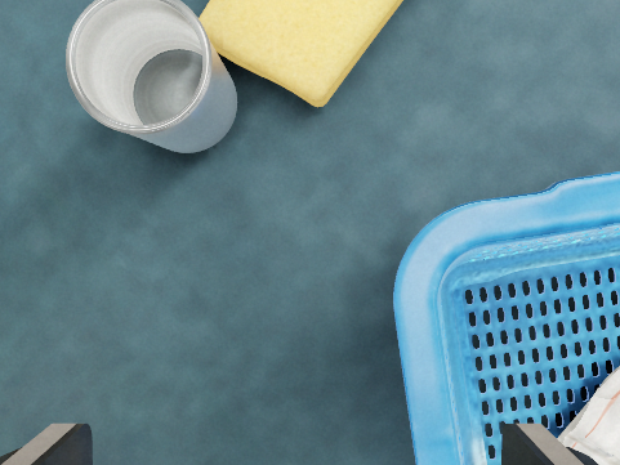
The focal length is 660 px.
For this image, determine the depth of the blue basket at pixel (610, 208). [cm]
About 24.0 centimeters

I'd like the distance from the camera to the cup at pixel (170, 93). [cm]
About 32.6 centimeters

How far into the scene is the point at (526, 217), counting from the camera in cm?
About 24.0 centimeters

